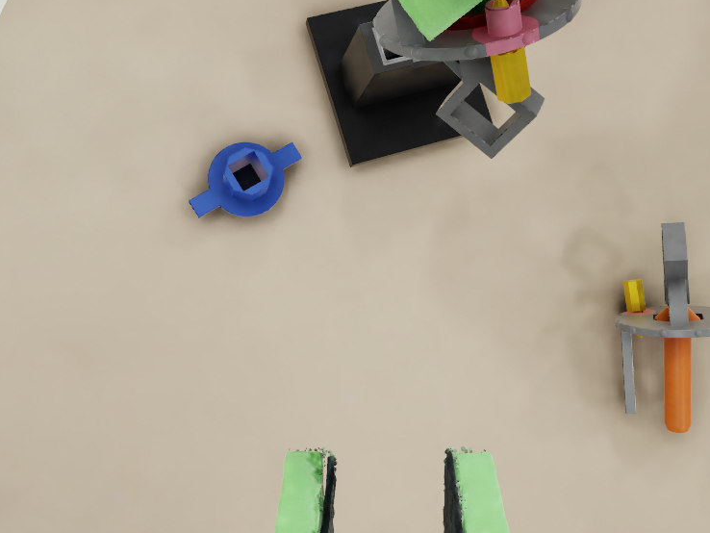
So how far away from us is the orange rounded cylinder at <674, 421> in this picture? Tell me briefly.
Roughly 43.4 centimeters from the viewpoint.
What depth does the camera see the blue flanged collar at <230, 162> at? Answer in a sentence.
It's 39.5 centimeters away.
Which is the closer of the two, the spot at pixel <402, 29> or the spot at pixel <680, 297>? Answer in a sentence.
The spot at pixel <402, 29> is nearer the lens.
